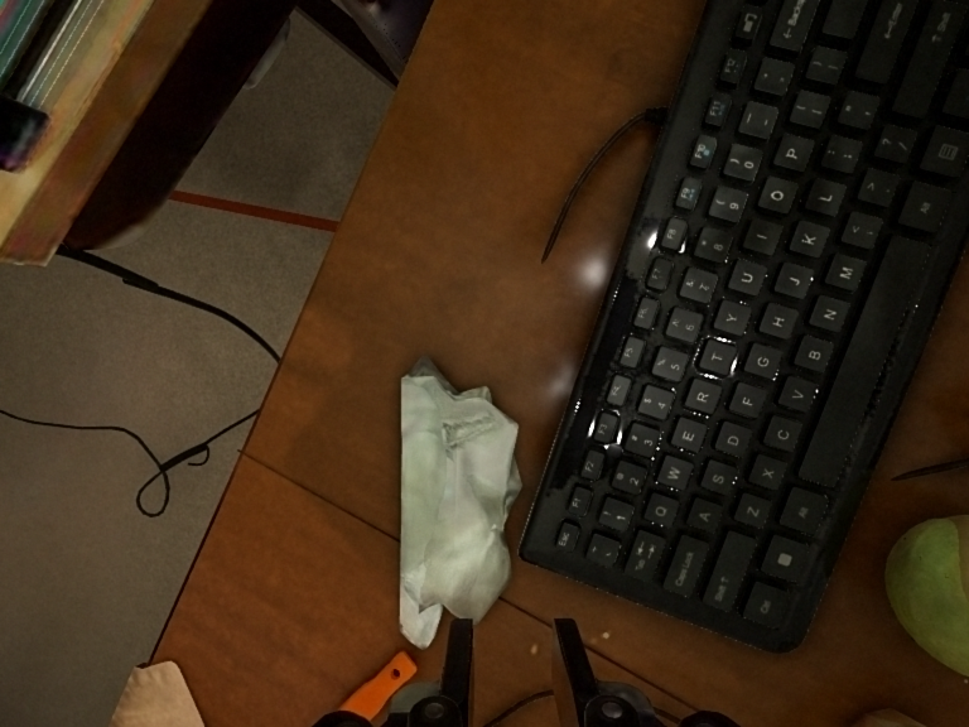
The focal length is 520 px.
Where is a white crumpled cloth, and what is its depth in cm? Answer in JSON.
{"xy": [453, 535], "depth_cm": 28.6}
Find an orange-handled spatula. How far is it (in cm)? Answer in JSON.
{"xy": [382, 685], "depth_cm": 29.8}
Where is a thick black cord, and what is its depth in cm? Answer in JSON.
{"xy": [138, 278], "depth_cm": 44.1}
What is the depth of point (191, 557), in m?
1.25
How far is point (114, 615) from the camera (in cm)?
130.7
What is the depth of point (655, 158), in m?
0.24
